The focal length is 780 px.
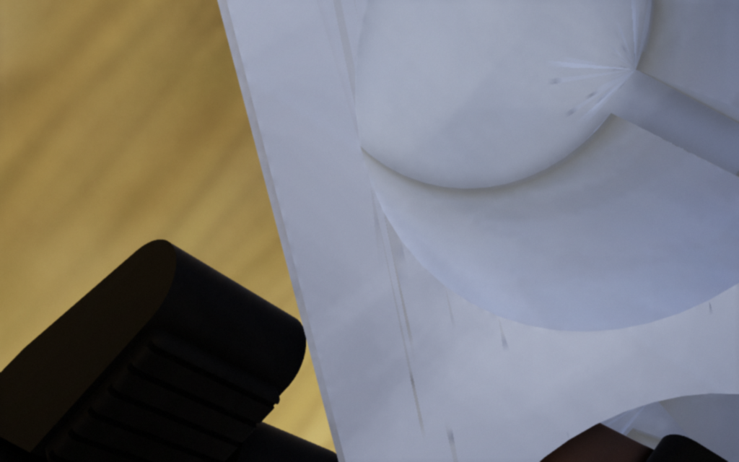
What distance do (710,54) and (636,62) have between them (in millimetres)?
19

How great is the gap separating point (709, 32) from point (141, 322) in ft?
0.28

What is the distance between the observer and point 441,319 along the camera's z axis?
0.08 m

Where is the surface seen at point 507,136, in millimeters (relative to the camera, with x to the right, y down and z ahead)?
(23, -16, 130)

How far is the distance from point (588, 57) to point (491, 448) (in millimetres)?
69

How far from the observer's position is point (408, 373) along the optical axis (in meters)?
0.09

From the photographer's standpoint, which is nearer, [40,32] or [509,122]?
[509,122]

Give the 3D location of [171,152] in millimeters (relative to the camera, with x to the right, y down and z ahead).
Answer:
(-56, -22, 219)

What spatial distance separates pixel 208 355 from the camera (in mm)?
92

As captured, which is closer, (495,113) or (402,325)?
(402,325)

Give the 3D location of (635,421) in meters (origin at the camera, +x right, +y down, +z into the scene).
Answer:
(0.054, 0.039, 0.158)

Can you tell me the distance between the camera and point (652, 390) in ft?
0.30

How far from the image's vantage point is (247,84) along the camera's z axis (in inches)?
2.78

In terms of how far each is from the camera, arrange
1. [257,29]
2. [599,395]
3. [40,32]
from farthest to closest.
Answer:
[40,32], [599,395], [257,29]

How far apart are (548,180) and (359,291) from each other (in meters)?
0.06

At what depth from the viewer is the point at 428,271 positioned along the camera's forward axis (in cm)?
8.1

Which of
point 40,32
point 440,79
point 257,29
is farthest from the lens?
point 40,32

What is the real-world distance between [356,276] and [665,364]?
3.9cm

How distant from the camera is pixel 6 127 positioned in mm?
208

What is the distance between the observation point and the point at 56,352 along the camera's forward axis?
9.6 centimetres

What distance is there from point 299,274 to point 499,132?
63 mm

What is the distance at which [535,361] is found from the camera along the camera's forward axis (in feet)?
0.28

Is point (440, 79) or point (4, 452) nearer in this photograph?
point (4, 452)
